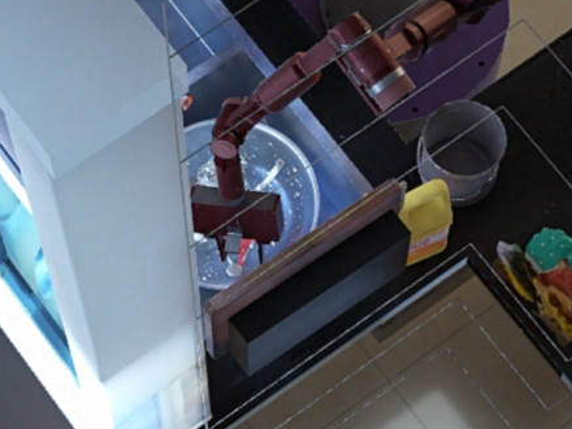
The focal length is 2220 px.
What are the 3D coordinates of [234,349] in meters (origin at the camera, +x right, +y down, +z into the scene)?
(-0.086, 0.225, 3.710)

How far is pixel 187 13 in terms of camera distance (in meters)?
4.357

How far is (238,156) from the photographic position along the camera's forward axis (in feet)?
12.640

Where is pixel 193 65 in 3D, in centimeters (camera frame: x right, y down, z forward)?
(-18.2, -29.2, 435.1)

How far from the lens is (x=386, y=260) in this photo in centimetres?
369.5

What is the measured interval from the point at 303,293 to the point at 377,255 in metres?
0.138

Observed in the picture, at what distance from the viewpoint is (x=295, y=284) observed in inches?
142.50

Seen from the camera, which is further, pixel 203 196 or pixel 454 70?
pixel 454 70

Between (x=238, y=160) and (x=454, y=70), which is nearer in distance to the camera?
(x=238, y=160)

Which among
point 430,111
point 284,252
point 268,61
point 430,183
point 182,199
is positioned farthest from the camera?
point 430,111

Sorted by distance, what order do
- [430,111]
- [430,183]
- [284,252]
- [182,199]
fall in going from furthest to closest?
[430,111] > [430,183] > [284,252] > [182,199]

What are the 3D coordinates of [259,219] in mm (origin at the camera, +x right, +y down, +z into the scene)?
(-47, 8, 3924)

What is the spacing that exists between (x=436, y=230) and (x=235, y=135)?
39.0cm

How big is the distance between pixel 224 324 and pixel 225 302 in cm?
8.8

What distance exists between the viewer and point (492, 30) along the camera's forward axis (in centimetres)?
473.5

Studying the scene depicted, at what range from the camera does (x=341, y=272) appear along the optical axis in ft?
11.900

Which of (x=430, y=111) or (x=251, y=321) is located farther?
(x=430, y=111)

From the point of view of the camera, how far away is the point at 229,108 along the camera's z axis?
384.7cm

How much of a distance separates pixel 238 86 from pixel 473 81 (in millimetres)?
633

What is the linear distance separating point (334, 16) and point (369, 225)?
3.768 ft

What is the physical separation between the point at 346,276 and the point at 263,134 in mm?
657

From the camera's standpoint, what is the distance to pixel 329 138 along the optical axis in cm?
409.1

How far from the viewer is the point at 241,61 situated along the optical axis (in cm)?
419.6
